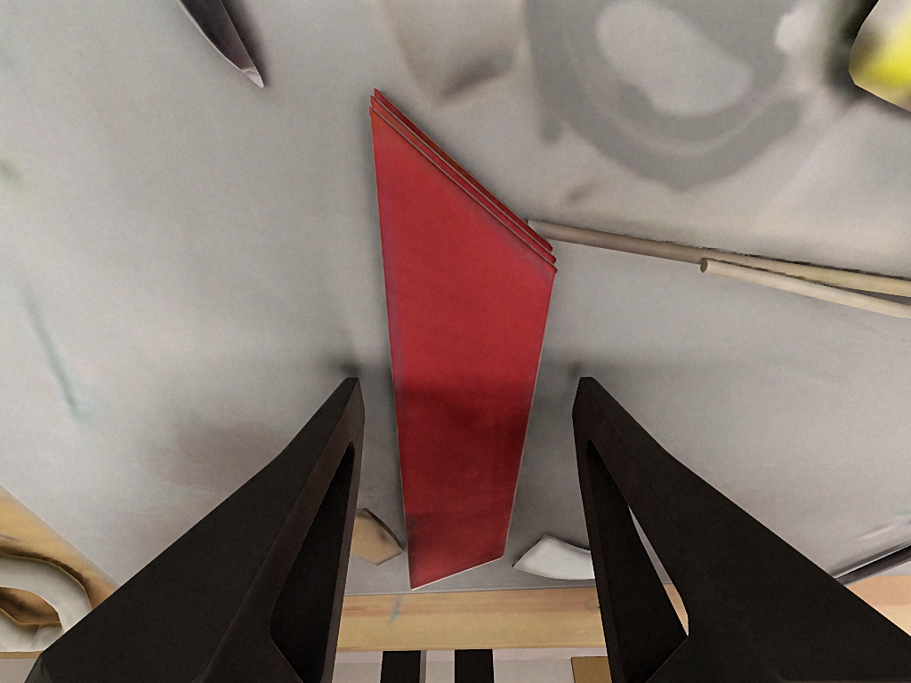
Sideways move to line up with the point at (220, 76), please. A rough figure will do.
Left 4 cm

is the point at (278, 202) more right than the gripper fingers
No

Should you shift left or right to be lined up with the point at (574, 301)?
Right

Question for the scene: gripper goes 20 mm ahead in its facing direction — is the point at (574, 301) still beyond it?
No

